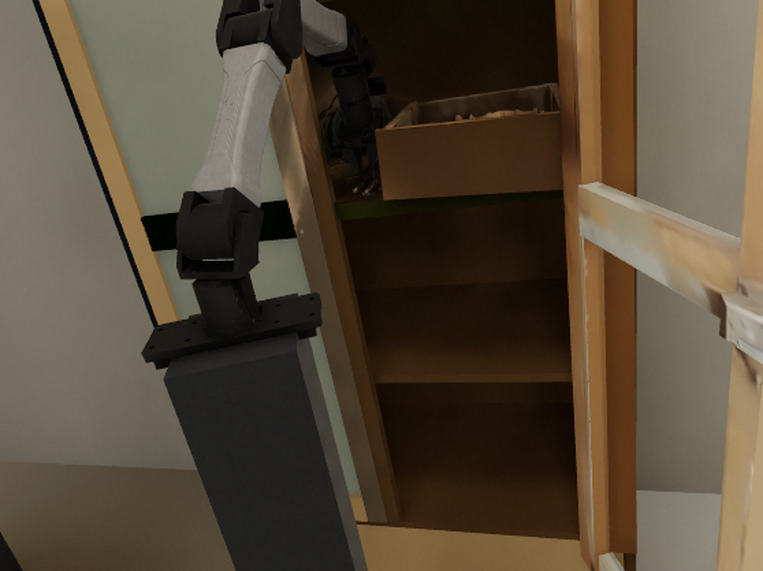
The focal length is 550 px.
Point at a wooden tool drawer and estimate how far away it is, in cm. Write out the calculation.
Position in the image: (446, 145)
Opposite edges: (377, 147), (560, 136)
Apparent size = √((560 - 377)² + (147 - 136)²) = 183 px
Physical size ≈ 28.6 cm
Depth = focal length × physical size / apparent size = 550 × 28.6 / 183 = 86.0 cm
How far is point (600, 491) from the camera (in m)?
1.016
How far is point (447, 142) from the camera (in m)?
0.889
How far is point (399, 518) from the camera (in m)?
1.309
